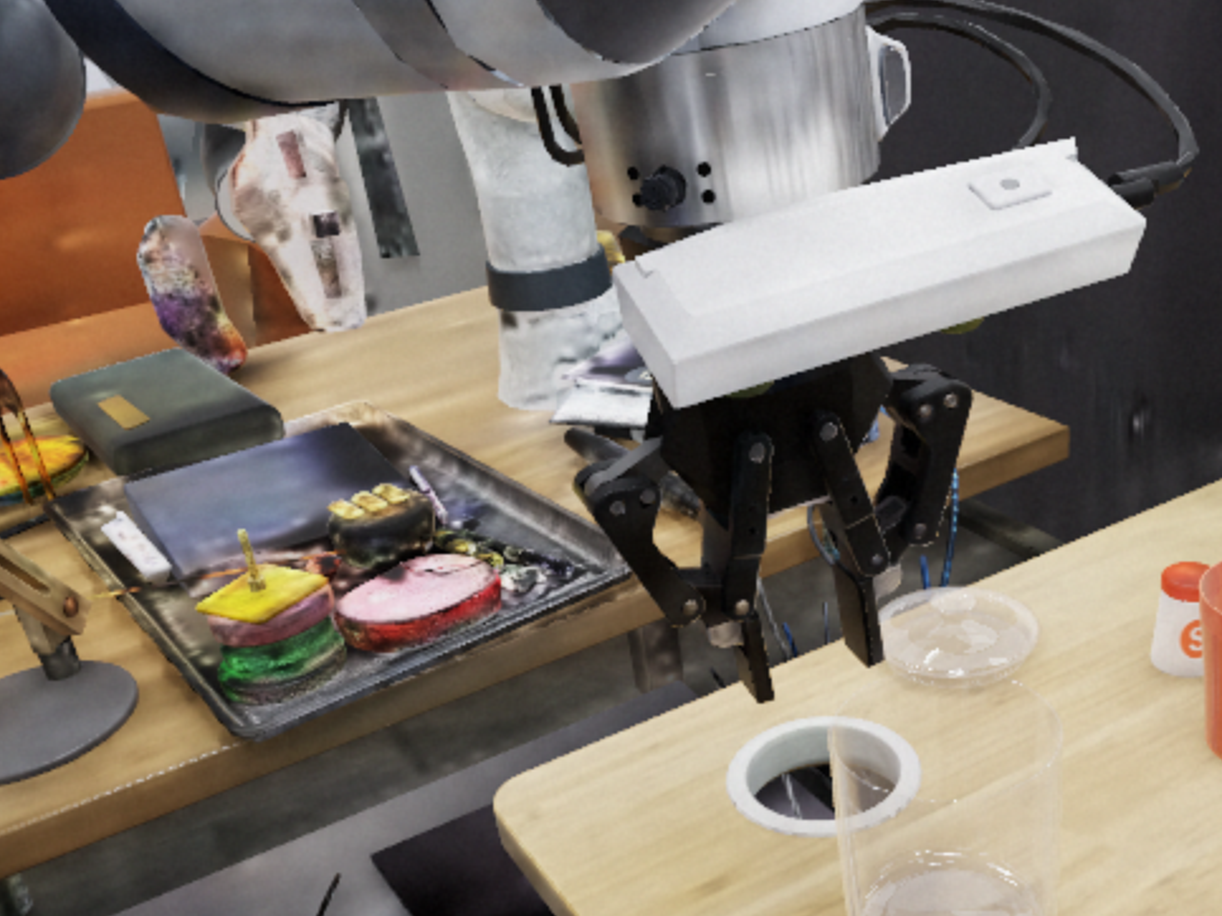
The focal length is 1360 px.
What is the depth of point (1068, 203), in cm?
35.2
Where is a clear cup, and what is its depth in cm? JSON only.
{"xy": [977, 818], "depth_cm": 48.5}
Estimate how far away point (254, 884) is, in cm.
173.2
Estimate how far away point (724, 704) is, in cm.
72.9
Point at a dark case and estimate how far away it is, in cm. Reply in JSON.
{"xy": [125, 433], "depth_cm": 133.1}
